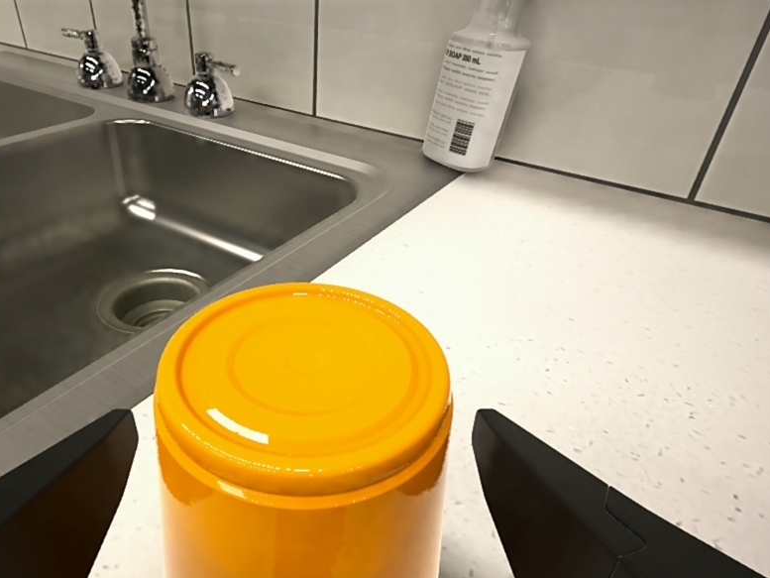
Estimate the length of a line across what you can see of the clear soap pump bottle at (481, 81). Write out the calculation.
Physical size ≈ 7.0 cm
Opposite edges: (442, 68), (515, 93)
Apparent size = √((515 − 442)² + (93 − 68)²) = 77 px
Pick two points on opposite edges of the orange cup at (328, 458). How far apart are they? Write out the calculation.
Physical size ≈ 5.3 cm
Opposite edges: (156, 458), (448, 458)
Apparent size = 448 − 156 = 292 px
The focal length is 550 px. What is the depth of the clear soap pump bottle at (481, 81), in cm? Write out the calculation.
Depth = focal length × physical size / apparent size = 550 × 7.0 / 77 = 50.0 cm
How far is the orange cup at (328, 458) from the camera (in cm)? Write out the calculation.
Depth = focal length × physical size / apparent size = 550 × 5.3 / 292 = 10.0 cm
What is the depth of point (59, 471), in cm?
9.7
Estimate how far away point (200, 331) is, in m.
0.115
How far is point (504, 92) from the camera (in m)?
0.469
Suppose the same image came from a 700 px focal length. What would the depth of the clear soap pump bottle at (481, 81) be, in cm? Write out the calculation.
Depth = focal length × physical size / apparent size = 700 × 7.0 / 77 = 63.6 cm
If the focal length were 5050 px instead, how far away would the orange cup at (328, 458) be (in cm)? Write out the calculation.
Depth = focal length × physical size / apparent size = 5050 × 5.3 / 292 = 91.7 cm
